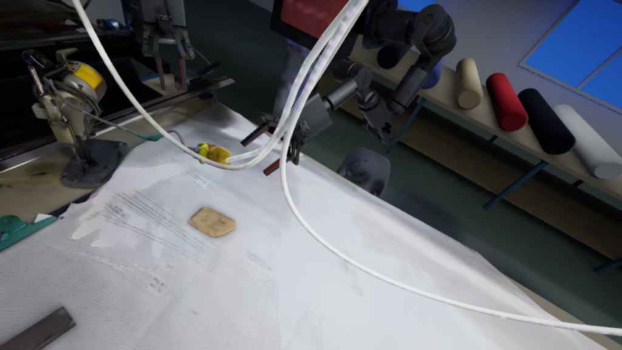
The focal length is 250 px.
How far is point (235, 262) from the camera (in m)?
0.739
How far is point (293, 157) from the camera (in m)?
0.628
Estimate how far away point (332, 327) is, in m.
0.697
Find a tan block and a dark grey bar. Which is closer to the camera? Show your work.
Tan block: at (213, 226), depth ≈ 77.6 cm
Dark grey bar: at (50, 326), depth ≈ 51.4 cm
Comparison: 51.4 < 77.6
Closer to the camera: dark grey bar
